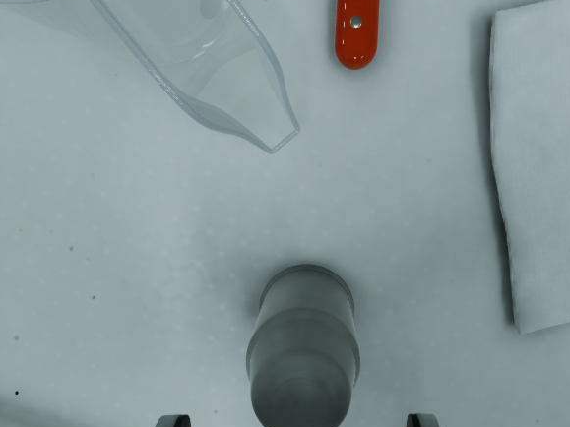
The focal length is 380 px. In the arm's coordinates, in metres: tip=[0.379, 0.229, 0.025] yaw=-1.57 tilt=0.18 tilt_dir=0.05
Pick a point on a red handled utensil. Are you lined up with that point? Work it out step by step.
Red handled utensil: pixel (357, 32)
Where the gripper would land: (306, 323)
Gap right in the image ≈ 0.021 m
Gap up in the image ≈ 0.126 m
Image right, in the arm's axes = (cos(yaw), sin(yaw)) = (cos(-1.57), sin(-1.57)) = (0.001, -1.000)
Image up, in the arm's axes = (-sin(yaw), cos(yaw)) = (1.000, 0.001)
Move = gap right · image right + gap up · image up = 0.021 · (0.001, -1.000) + 0.126 · (1.000, 0.001) = (0.126, -0.021) m
Target = tip + move = (0.379, 0.229) + (0.126, -0.021) = (0.505, 0.208) m
Distance to move = √(0.126² + (-0.021)²) = 0.128 m
Lined up (within 0.02 m)? 0.128 ≥ 0.02, so no
